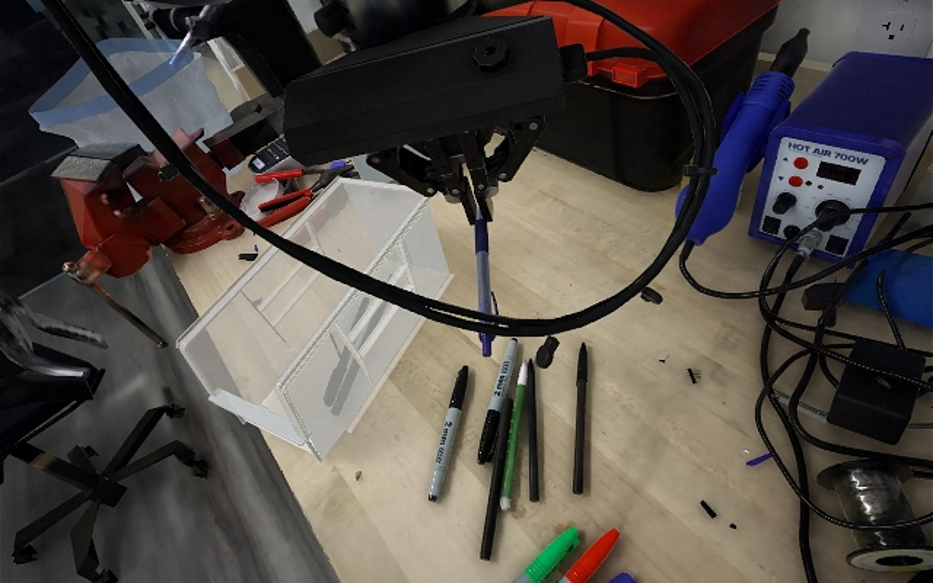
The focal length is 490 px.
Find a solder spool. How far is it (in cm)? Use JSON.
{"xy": [860, 478], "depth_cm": 32.7}
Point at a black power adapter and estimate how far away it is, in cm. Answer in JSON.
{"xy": [871, 401], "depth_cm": 35.3}
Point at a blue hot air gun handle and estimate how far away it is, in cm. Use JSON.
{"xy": [731, 177], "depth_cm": 48.1}
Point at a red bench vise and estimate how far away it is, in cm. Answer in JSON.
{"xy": [115, 248], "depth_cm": 70.0}
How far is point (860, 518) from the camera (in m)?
0.32
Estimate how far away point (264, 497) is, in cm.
151.4
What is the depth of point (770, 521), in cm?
36.1
